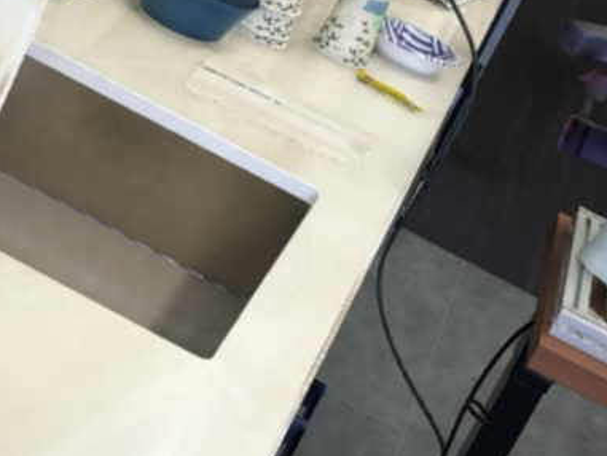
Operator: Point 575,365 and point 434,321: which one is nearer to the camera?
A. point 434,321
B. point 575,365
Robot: B
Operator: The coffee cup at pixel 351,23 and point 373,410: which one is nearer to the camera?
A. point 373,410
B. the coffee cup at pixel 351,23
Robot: B
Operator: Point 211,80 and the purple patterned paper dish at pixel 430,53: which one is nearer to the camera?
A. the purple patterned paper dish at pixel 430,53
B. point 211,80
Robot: B
